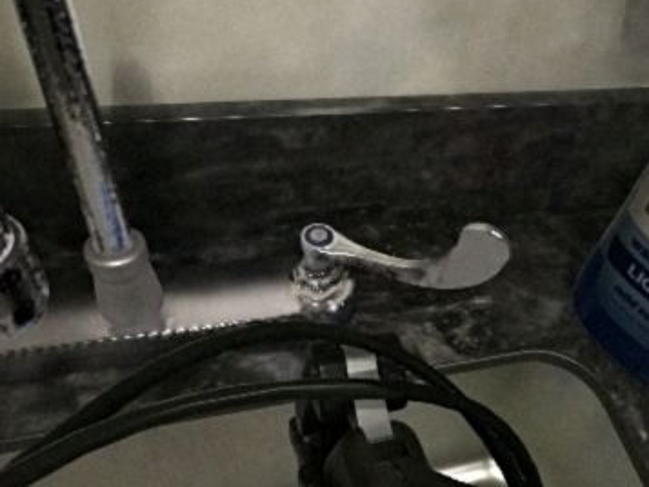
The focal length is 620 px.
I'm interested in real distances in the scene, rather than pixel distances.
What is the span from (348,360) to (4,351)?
0.233 m

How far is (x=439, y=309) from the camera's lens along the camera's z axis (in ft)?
1.310

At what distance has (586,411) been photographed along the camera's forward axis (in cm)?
38.7

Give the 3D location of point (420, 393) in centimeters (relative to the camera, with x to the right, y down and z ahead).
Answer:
(2.2, 3.3, 13.5)

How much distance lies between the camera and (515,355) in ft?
1.241

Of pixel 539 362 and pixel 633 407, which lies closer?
pixel 633 407

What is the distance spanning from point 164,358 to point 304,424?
98 mm

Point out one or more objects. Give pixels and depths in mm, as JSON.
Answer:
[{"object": "faucet handle", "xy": [453, 271], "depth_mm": 325}]

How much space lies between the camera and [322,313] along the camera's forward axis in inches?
14.48

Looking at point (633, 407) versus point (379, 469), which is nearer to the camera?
point (379, 469)

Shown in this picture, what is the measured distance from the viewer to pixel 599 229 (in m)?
0.455

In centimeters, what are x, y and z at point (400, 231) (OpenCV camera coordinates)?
(5.7, -0.8, 44.5)

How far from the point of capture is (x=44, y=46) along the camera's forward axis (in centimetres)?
24.0

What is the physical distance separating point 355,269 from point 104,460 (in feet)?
0.602

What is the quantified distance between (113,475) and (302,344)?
13.4cm

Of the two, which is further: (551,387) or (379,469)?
(551,387)

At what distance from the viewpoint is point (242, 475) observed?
42.7cm

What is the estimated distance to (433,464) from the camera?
0.465 metres
